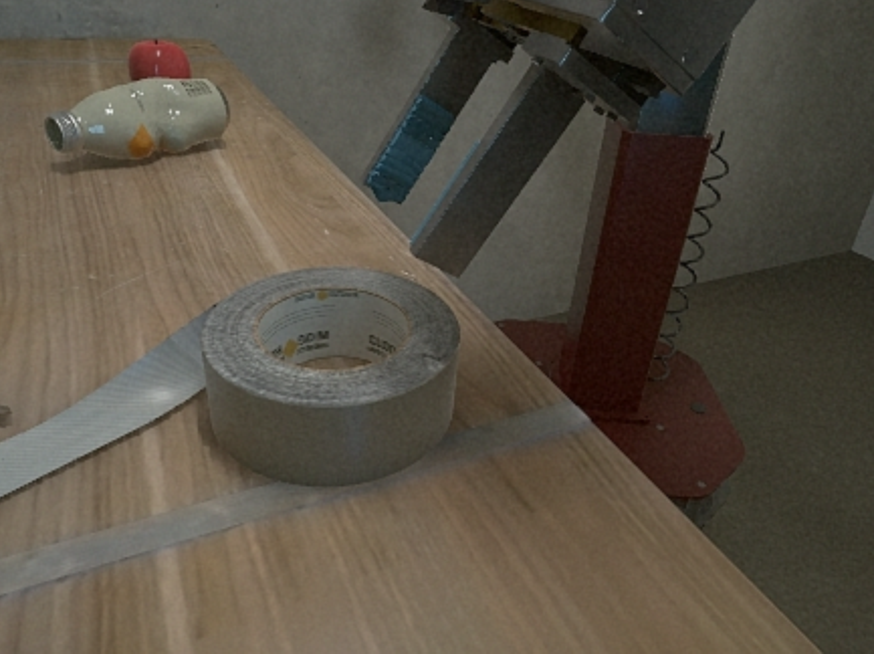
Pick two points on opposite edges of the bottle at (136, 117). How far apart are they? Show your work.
True span: about 7.5 cm
Opposite edges: (131, 83), (143, 157)
Span in pixels = sqrt((143 - 131)^2 + (157 - 83)^2) = 75 px
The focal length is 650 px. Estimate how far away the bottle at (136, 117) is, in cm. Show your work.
Depth = focal length * true span / span in pixels = 650 * 7.5 / 75 = 65.0 cm
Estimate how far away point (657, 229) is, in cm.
103.0
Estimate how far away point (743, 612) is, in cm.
25.9
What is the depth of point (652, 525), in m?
0.295
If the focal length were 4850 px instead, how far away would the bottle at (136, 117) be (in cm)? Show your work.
Depth = focal length * true span / span in pixels = 4850 * 7.5 / 75 = 485.0 cm
